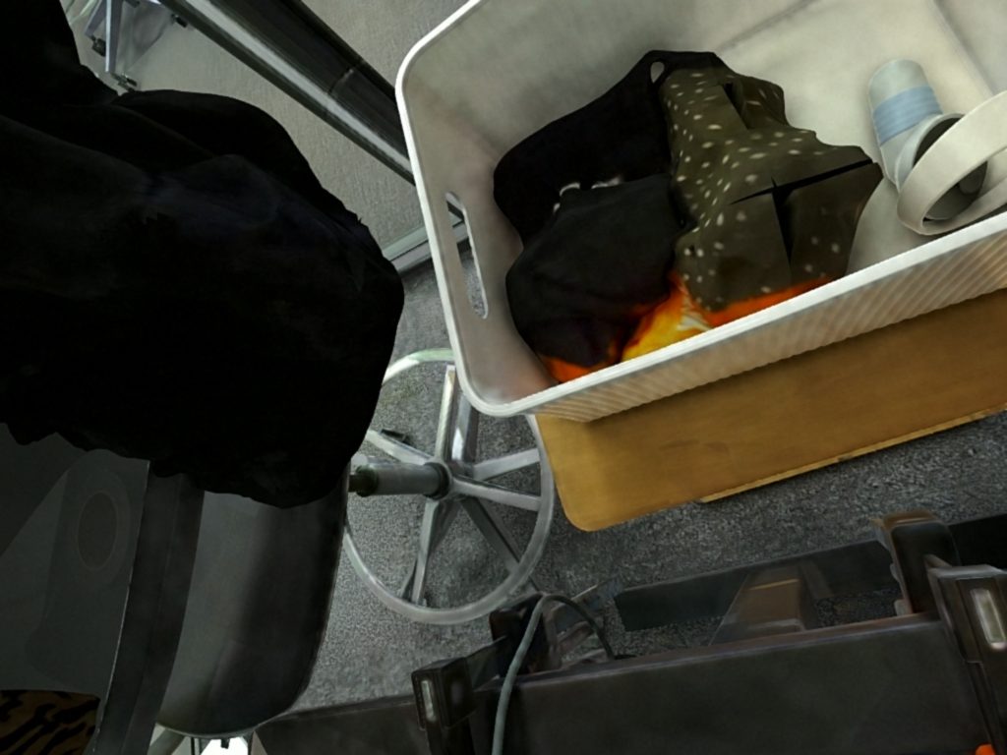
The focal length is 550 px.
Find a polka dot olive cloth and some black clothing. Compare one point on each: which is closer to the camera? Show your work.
Polka dot olive cloth: pixel (785, 214), depth ~ 33.6 cm
Black clothing: pixel (582, 283), depth ~ 39.3 cm
Compare the depths: 33.6 < 39.3
Closer: polka dot olive cloth
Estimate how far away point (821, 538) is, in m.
0.931
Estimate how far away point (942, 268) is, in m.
0.272
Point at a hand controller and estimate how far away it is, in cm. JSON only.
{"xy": [914, 122], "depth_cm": 35.7}
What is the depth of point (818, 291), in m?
0.245
